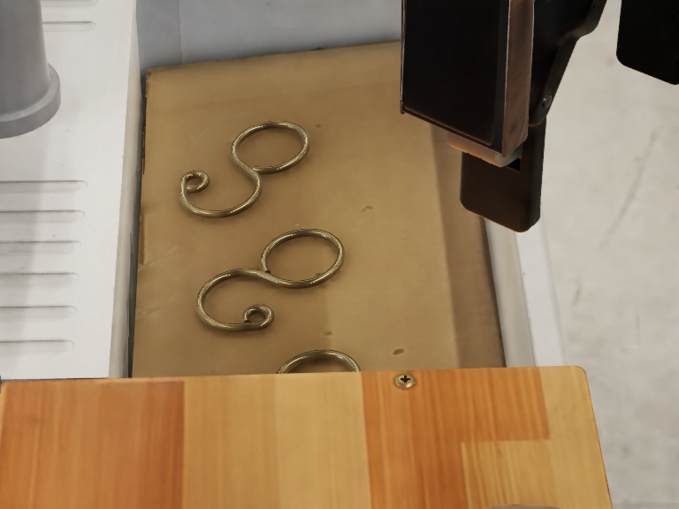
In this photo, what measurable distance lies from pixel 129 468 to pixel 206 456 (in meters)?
0.025

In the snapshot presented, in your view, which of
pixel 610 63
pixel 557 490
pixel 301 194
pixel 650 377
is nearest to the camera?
pixel 557 490

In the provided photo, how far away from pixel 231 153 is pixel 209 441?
0.299 meters

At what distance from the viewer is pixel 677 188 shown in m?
1.781

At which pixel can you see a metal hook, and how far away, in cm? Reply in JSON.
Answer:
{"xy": [251, 172], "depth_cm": 98.6}

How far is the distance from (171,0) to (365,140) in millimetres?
120

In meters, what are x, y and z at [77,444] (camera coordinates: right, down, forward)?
(-0.086, 0.063, 0.719)

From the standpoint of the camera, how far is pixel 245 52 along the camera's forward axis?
1055 millimetres

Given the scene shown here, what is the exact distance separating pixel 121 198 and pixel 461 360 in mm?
153

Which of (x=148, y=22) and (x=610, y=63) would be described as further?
(x=610, y=63)

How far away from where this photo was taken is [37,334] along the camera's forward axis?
0.763 metres

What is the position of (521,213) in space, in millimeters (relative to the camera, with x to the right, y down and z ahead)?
(48, -11, 573)

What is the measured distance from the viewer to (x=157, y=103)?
1.038 meters

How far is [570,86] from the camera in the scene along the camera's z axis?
1.894 m

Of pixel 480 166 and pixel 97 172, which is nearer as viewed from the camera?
pixel 480 166

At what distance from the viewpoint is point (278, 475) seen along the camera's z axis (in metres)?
0.708

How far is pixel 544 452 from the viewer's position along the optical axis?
71.7 centimetres

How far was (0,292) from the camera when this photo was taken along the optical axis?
30.71 inches
